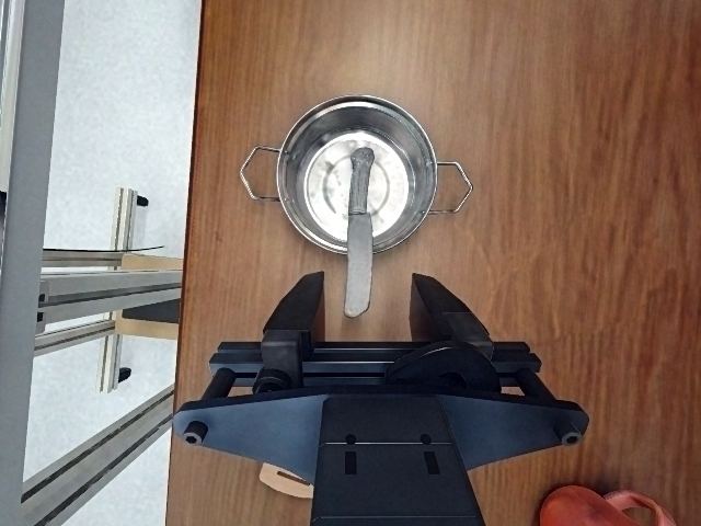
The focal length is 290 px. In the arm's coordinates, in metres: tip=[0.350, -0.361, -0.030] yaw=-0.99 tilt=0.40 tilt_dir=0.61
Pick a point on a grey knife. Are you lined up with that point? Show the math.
Grey knife: pixel (362, 253)
Going straight down, the gripper lands at: (364, 289)
Offset right in the picture ≈ -0.001 m
Offset up in the picture ≈ 0.021 m
Picture right, in the arm's axes = (cos(yaw), sin(yaw)) = (cos(-0.99), sin(-0.99)) = (0.549, -0.836)
Picture up, in the arm's axes = (-sin(yaw), cos(yaw)) = (0.836, 0.549)
Move = offset right × picture right + offset up × picture up = -0.001 × (0.549, -0.836) + 0.021 × (0.836, 0.549) = (0.017, 0.012) m
New position = tip + move = (0.350, -0.361) + (0.017, 0.012) = (0.367, -0.349) m
Distance to move = √(0.017² + 0.012²) = 0.021 m
Lined up (within 0.02 m)? 0.021 ≥ 0.02, so no
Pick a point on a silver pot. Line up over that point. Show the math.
Silver pot: pixel (321, 140)
Going straight down, the gripper lands at: (364, 289)
Offset right in the picture ≈ -0.029 m
Offset up in the picture ≈ 0.102 m
Picture right, in the arm's axes = (cos(yaw), sin(yaw)) = (cos(-0.99), sin(-0.99)) = (0.549, -0.836)
Picture up, in the arm's axes = (-sin(yaw), cos(yaw)) = (0.836, 0.549)
Move = offset right × picture right + offset up × picture up = -0.029 × (0.549, -0.836) + 0.102 × (0.836, 0.549) = (0.069, 0.080) m
New position = tip + move = (0.350, -0.361) + (0.069, 0.080) = (0.419, -0.281) m
Distance to move = √(0.069² + 0.080²) = 0.106 m
Lined up before moving (within 0.02 m)? 0.106 ≥ 0.02, so no
